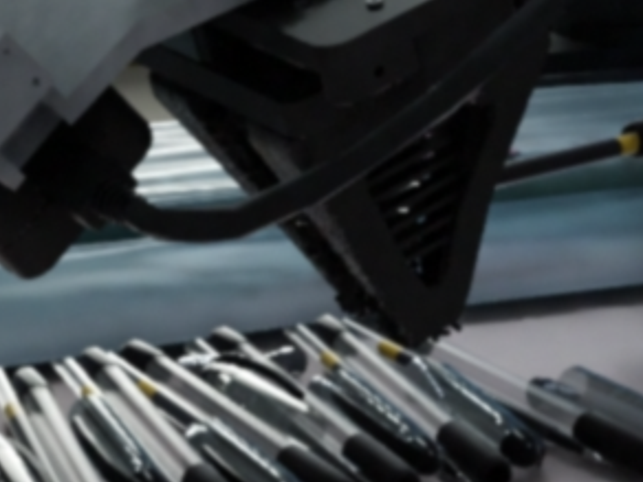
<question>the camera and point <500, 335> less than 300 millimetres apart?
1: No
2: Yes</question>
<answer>1: No</answer>
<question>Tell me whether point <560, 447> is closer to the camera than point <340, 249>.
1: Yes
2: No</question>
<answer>2: No</answer>
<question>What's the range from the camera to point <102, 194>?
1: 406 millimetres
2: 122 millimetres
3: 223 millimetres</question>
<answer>1: 406 millimetres</answer>
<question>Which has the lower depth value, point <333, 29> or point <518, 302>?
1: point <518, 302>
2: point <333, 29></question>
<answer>2: point <333, 29></answer>
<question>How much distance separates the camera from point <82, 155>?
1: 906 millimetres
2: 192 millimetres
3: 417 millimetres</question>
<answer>3: 417 millimetres</answer>
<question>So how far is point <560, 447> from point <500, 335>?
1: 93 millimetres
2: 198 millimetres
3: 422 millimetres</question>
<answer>1: 93 millimetres</answer>
